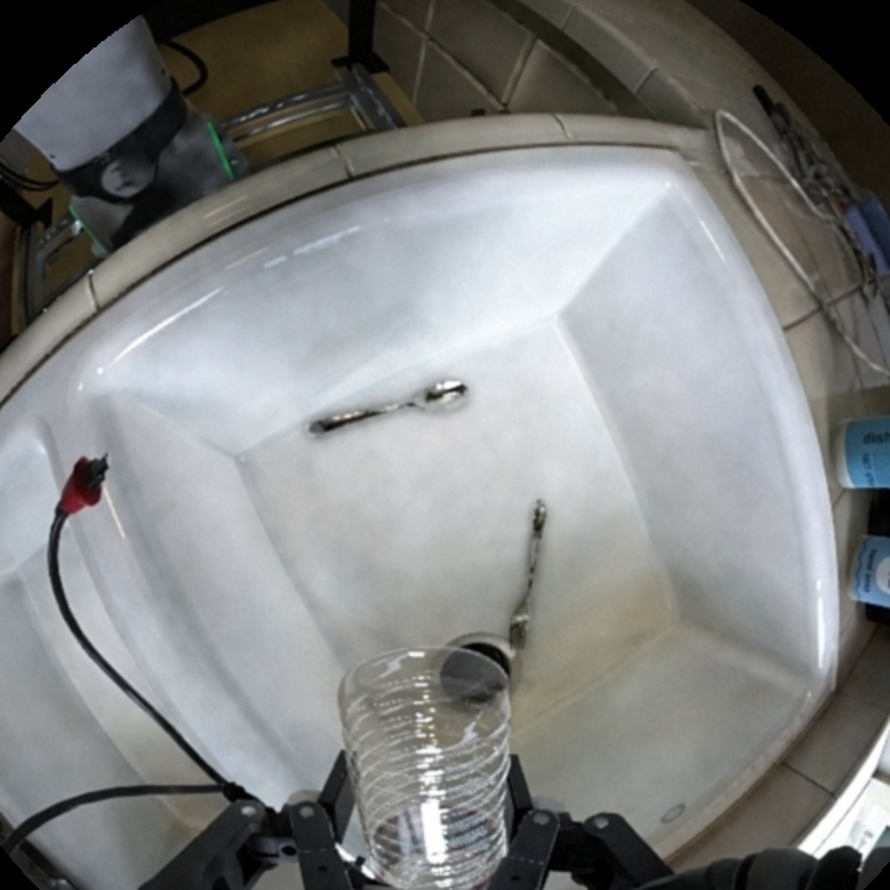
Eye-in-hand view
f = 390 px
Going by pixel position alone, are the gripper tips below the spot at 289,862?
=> No.
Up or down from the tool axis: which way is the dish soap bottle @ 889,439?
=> Go up.
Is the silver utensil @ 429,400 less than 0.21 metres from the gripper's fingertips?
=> no
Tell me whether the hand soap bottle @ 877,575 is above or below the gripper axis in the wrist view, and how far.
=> A correction of 0.046 metres up.
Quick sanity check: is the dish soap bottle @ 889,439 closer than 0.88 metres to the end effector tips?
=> yes
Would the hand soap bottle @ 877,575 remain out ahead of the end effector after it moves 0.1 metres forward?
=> no
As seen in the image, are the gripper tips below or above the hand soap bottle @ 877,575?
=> In the image, the gripper tips are below the hand soap bottle @ 877,575.
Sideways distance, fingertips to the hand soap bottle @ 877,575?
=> About 0.391 metres right.
